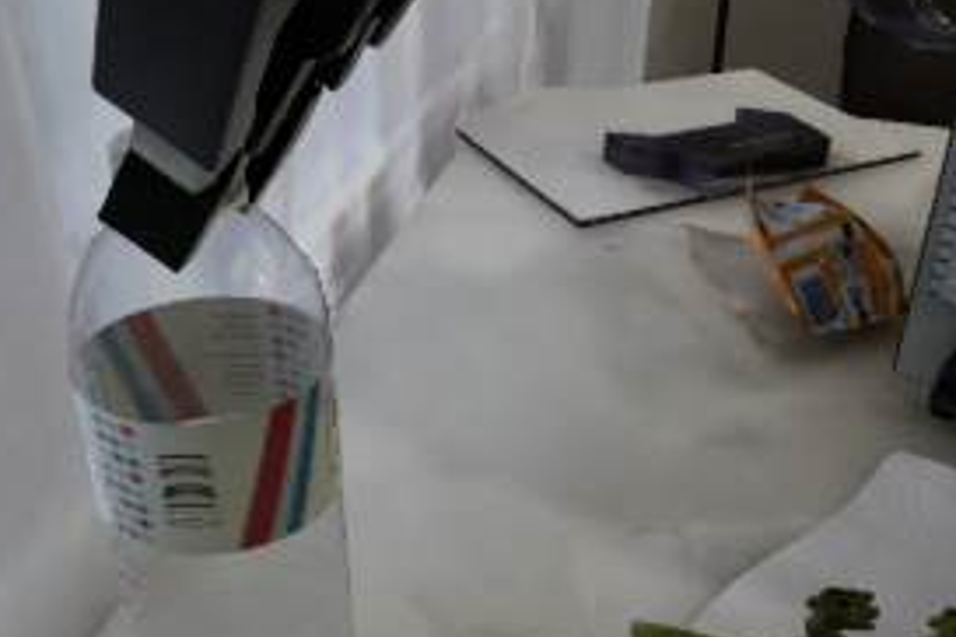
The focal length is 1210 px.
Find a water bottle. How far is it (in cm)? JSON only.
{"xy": [222, 523], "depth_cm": 29.3}
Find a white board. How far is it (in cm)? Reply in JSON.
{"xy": [551, 173], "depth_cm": 82.3}
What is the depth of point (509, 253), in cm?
73.4
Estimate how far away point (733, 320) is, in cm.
67.9
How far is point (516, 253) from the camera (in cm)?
73.5
